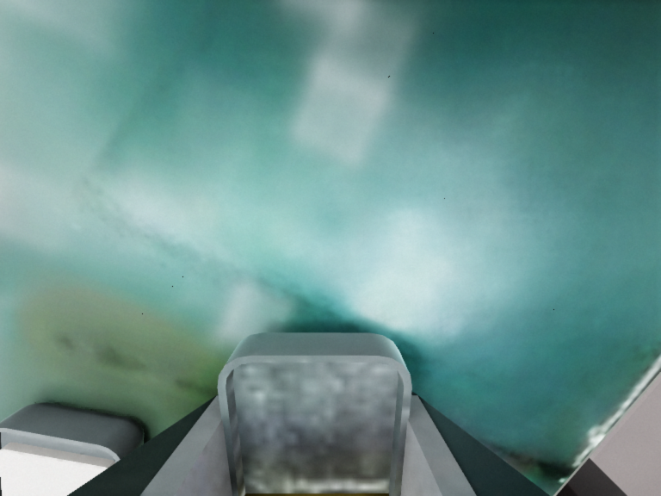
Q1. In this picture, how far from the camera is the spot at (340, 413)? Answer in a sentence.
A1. It's about 2.4 in away.

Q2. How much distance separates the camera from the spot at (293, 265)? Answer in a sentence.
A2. It's roughly 3.1 in from the lens.

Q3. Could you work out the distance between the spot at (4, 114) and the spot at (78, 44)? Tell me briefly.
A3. 1.3 in or so.

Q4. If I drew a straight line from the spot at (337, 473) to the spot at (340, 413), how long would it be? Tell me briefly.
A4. 0.8 in or so.

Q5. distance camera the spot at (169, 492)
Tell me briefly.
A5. Approximately 1.6 in.

